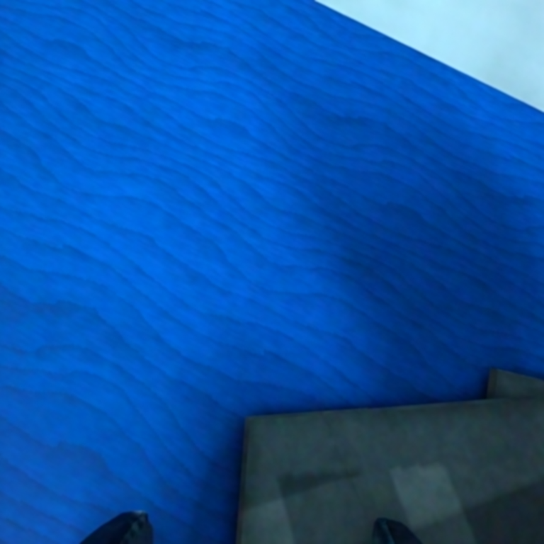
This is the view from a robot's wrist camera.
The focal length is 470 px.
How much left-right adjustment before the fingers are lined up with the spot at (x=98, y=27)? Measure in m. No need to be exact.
Left 0.06 metres.
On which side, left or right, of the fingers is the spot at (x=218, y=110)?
Left.
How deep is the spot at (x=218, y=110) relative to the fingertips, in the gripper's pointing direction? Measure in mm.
103 millimetres.
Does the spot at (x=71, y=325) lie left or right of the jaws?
Left.
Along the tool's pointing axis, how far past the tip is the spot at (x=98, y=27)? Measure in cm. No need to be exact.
12 centimetres.
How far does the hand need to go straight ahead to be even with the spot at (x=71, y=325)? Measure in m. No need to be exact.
0.05 metres.
